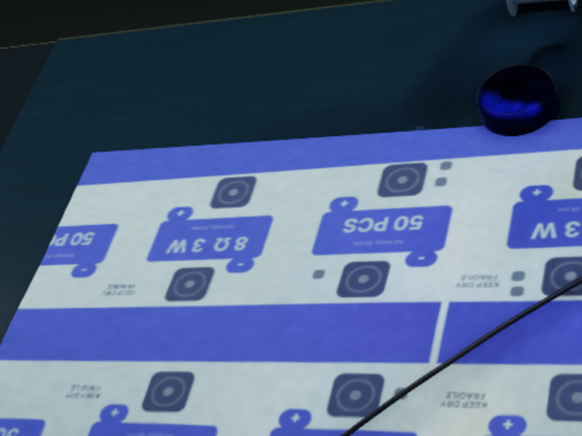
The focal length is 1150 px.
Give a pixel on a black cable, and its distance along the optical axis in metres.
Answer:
[442,365], 1.297 metres

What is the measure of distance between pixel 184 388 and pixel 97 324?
0.193m

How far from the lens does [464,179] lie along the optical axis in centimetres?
150.9

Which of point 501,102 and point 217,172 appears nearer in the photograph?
point 501,102

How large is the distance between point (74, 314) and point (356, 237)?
16.25 inches

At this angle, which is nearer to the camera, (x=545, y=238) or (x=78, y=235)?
(x=545, y=238)

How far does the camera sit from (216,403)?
141.7cm

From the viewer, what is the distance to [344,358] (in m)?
1.389

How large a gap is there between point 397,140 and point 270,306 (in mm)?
304

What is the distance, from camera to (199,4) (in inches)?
130.62

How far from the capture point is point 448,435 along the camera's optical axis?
1275 millimetres

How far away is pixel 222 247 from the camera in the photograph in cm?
159.1

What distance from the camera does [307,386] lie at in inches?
54.46

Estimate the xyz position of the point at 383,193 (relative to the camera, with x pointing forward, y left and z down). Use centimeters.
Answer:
(154.5, -12.4, -3.3)

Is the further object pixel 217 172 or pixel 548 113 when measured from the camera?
pixel 217 172

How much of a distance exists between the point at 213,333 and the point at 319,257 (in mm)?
169

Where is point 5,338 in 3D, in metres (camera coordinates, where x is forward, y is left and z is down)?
(1.623, 0.402, 0.169)

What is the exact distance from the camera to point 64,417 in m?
1.492
